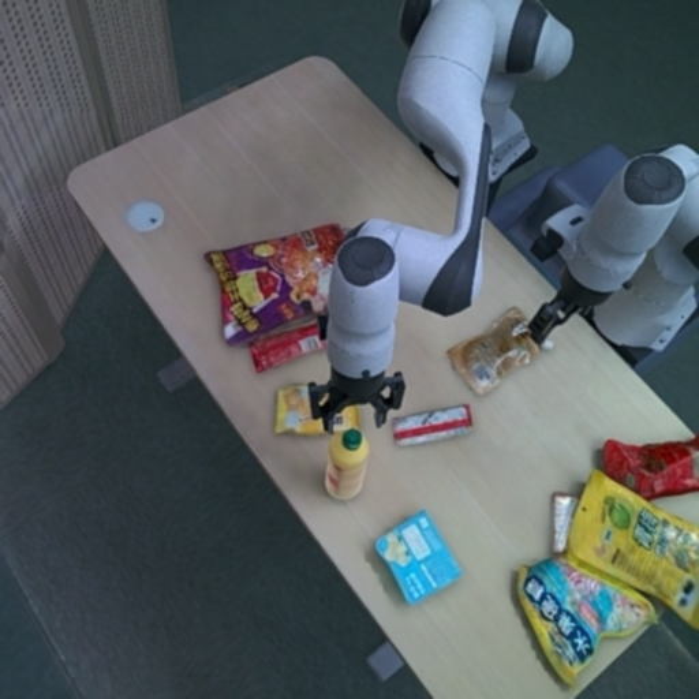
Depth to the large purple snack bag @ [292, 287], please. I need it in metres. Leave out the unit.
1.52
How far does the camera sit from the brown pouch @ [478, 355]? I need it in metres. Leave out the unit.
1.51
Not the pixel distance, the real one: how far is the large purple snack bag @ [292, 287] from the red snack packet @ [292, 340]? I need it in metres. Leave out the unit.
0.11
What depth would a depth sensor at the camera report for the yellow bottle @ [348, 463]? I need it in metres. Leave out the unit.
1.22
Tell me the distance from the viewpoint to the blue box @ [414, 550]. I need it in metres. Leave out the unit.
1.31
Let me know the depth of the red snack packet @ [292, 340]. I need it in metres. Leave out the unit.
1.49
Is the separation between pixel [440, 92] and the camera under 2.1m?
Yes
